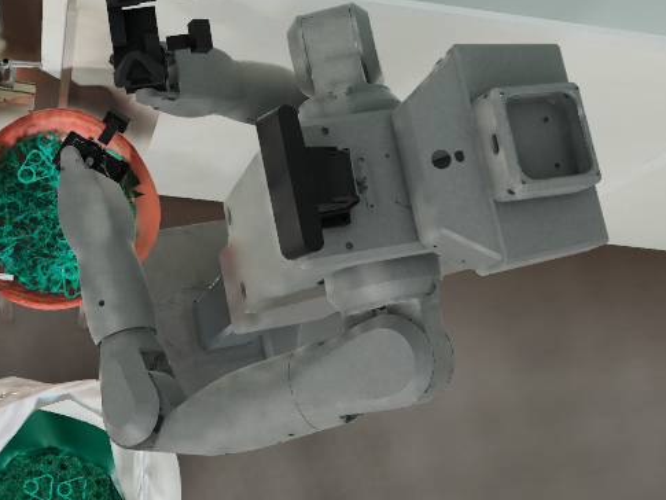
Would the spot at <383, 125> be farther from the viewpoint than the spot at <166, 296>? Return a boolean.
Answer: false
If you measured from the camera, how much farther would the spot at <267, 322> be than the spot at <479, 116>? [meters]
Answer: 0.6 meters
Compare the depth of the spot at <73, 456> and the spot at <217, 401>. Which is farther?
Answer: the spot at <73, 456>
